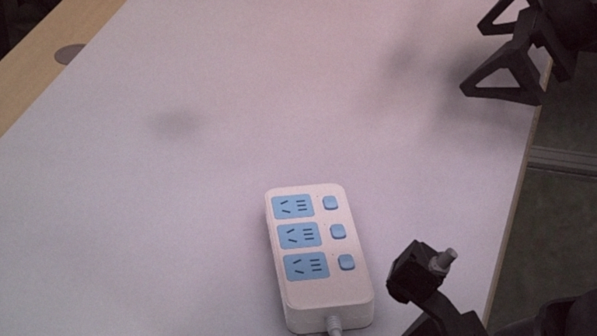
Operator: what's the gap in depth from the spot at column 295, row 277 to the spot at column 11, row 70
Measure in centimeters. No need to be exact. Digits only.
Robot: 39
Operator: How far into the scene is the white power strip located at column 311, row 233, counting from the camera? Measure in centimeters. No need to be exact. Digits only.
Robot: 101
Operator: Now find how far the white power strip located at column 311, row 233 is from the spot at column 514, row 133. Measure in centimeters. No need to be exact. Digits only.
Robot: 28
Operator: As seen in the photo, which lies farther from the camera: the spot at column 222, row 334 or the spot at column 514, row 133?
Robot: spot at column 514, row 133
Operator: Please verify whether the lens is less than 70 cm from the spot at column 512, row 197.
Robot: no
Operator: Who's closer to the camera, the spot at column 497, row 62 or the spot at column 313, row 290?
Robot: spot at column 313, row 290
